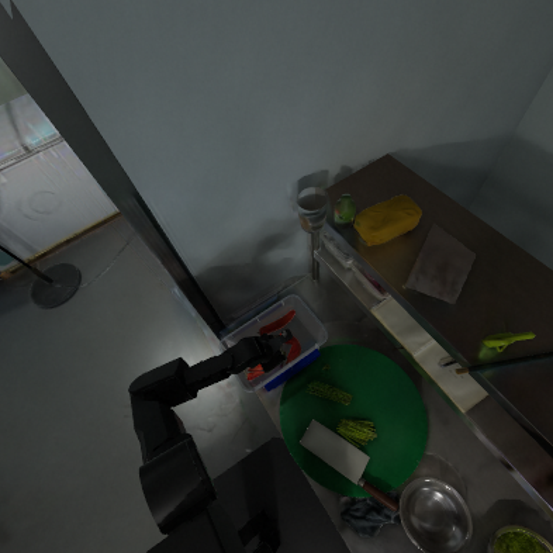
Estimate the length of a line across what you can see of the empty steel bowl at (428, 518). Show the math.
True size: about 18.8 cm
Opposite edges: (406, 532), (465, 503)
Size in pixels = sqrt((465 - 406)^2 + (532 - 503)^2) = 66 px
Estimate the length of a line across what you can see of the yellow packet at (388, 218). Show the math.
True size: about 17.1 cm
Opposite edges: (357, 233), (417, 206)
Size in pixels = sqrt((417 - 357)^2 + (233 - 206)^2) = 66 px
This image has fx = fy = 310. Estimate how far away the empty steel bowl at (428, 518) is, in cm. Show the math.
Distance from the camera = focal length * true size / size in pixels = 310 * 18.8 / 66 = 88.3 cm
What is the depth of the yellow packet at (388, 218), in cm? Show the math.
Distance from the camera = focal length * true size / size in pixels = 310 * 17.1 / 66 = 80.3 cm
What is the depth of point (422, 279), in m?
0.80
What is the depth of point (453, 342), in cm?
72.0
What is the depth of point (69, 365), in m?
2.21
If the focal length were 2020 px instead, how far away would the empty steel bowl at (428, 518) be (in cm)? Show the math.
Distance from the camera = focal length * true size / size in pixels = 2020 * 18.8 / 66 = 575.4 cm
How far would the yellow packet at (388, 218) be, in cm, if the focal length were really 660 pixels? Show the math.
Distance from the camera = focal length * true size / size in pixels = 660 * 17.1 / 66 = 171.0 cm
